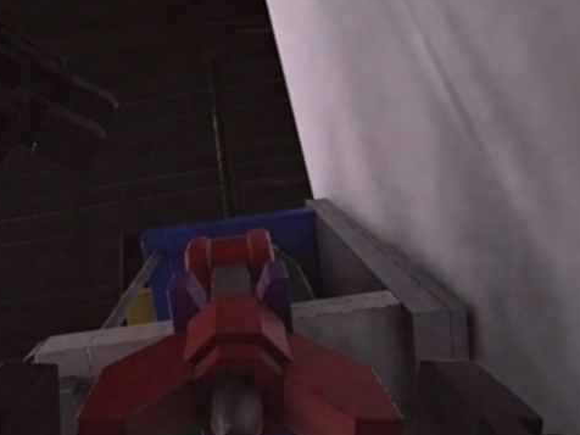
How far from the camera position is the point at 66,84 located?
0.162m

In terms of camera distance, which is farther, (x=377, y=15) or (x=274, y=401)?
(x=377, y=15)

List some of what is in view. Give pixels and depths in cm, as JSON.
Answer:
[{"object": "wing nut", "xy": [358, 434], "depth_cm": 6.6}]

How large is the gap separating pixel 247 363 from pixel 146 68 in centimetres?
158.0

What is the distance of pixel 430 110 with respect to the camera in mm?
148

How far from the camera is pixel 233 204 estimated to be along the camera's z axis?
1.216 meters

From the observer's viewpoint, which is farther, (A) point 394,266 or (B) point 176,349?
(A) point 394,266

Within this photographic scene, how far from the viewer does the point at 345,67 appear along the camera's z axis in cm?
24.3

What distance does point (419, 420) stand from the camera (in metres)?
0.081

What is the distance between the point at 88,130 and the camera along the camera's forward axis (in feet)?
0.478

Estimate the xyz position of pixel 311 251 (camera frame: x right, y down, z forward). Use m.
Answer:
(0.013, 0.023, 0.306)

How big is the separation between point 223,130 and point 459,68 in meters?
1.270

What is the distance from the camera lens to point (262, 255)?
0.133 metres

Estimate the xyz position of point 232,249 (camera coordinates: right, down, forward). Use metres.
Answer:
(-0.018, 0.010, 0.137)

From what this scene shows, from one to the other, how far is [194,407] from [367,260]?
127 millimetres

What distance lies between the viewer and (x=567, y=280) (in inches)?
3.86

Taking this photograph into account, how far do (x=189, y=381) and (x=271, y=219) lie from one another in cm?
22.8
